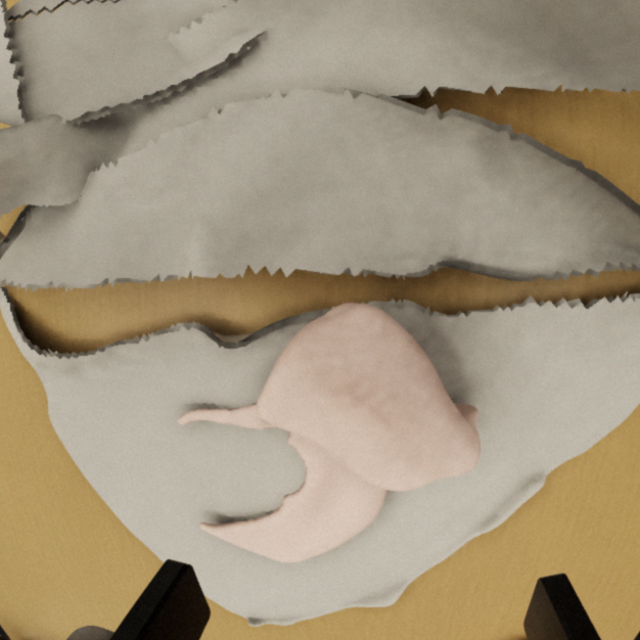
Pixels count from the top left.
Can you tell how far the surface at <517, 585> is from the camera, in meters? The surface at <517, 585> sits about 0.199 m away.
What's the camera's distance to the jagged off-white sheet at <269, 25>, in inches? That's 5.8 in.
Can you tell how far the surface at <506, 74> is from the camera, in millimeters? Maybe 119 mm.
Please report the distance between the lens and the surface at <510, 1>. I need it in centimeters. Roughly 9.1 cm from the viewpoint.
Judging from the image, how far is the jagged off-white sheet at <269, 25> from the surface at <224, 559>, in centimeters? roughly 30.9 cm
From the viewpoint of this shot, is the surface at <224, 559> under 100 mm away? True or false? false
